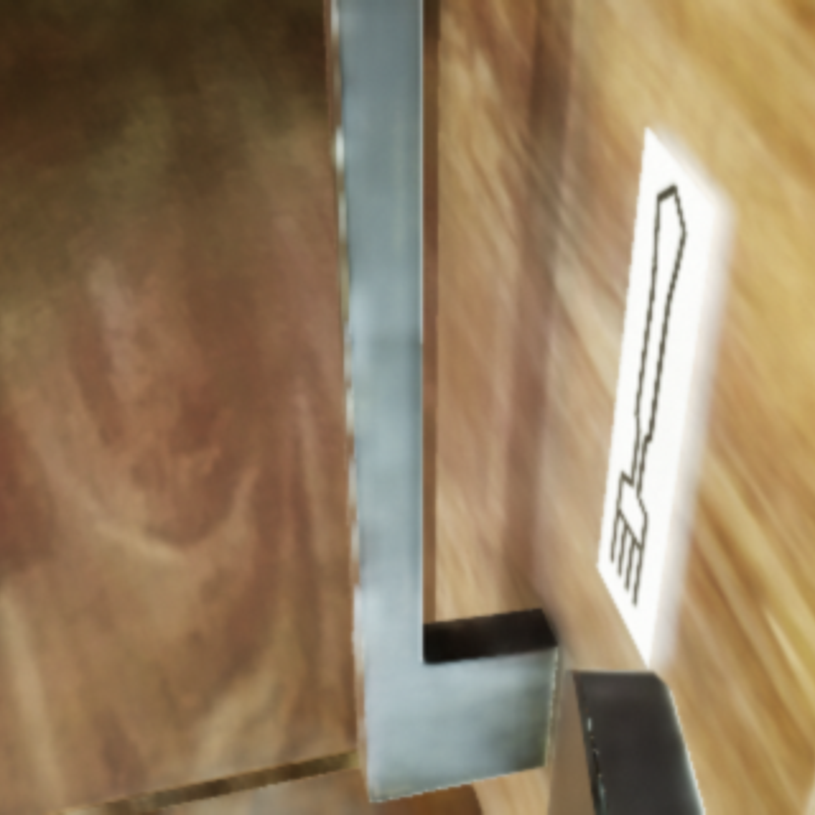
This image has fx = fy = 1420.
Prompt: Point 793,210 or point 615,319 — which is the hand nearer to?
A. point 615,319
B. point 793,210
Response: B.

Prompt: Determine if point 612,189 is positioned left of the end effector.
A. No
B. Yes
Response: A.

Prompt: How much reach is still needed along the approach axis to get level with point 612,189?
A. 93 millimeters
B. 54 millimeters
C. 158 millimeters
D. 270 millimeters
Response: A.

